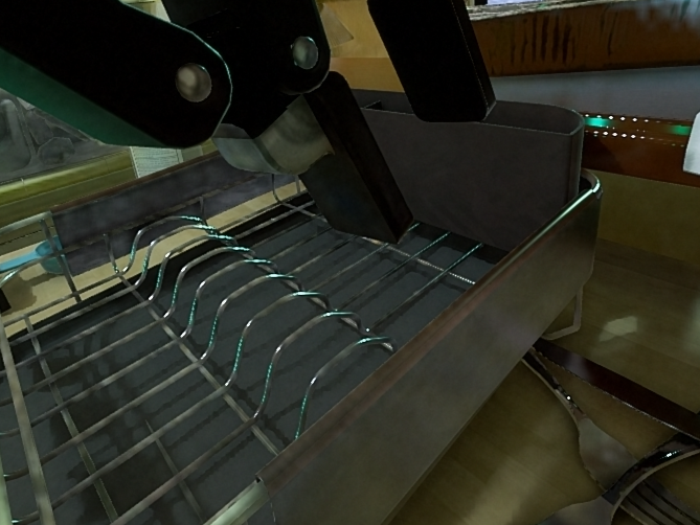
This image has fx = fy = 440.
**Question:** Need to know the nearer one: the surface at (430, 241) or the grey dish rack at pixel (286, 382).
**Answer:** grey dish rack at pixel (286, 382)

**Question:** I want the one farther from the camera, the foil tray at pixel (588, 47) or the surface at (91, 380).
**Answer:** foil tray at pixel (588, 47)

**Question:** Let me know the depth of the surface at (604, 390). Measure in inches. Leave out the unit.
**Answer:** 11.8

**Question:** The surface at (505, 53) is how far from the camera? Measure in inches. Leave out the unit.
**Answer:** 16.8

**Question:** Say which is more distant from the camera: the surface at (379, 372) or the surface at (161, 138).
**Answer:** surface at (379, 372)

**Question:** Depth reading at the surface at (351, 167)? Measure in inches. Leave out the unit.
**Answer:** 3.1

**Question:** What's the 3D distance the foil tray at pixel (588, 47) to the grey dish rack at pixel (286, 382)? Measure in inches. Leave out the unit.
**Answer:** 15.9

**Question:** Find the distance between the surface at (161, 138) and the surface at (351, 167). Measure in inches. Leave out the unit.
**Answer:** 1.5

